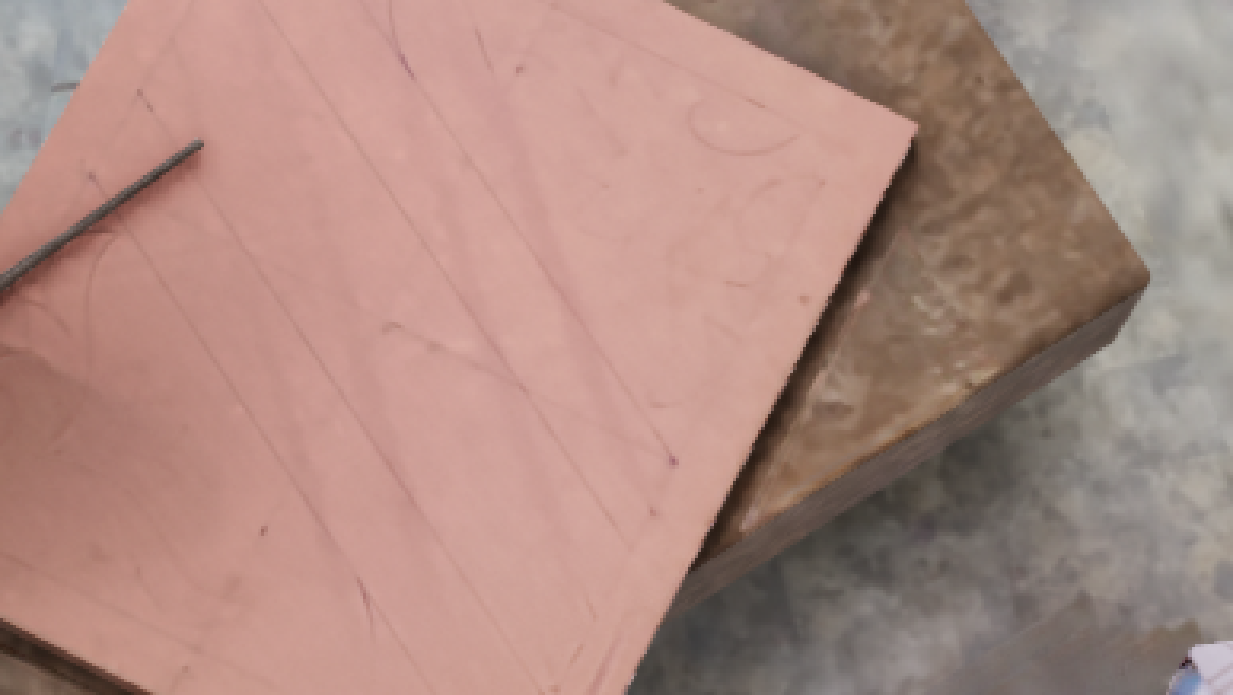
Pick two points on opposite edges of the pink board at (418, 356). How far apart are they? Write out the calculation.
Actual span ≈ 27.5 cm
Edges: (35, 156), (719, 513)
Span in the image = √((719 - 35)² + (513 - 156)²) = 772 px
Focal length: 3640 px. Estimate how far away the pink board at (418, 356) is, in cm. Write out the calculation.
Depth = focal length · actual span / span in the image = 3640 · 27.5 / 772 = 129.7 cm
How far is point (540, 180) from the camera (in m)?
1.31
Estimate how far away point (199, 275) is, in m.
1.29
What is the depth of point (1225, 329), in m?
1.46
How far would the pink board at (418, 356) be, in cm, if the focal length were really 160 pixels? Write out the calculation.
Depth = focal length · actual span / span in the image = 160 · 27.5 / 772 = 5.7 cm
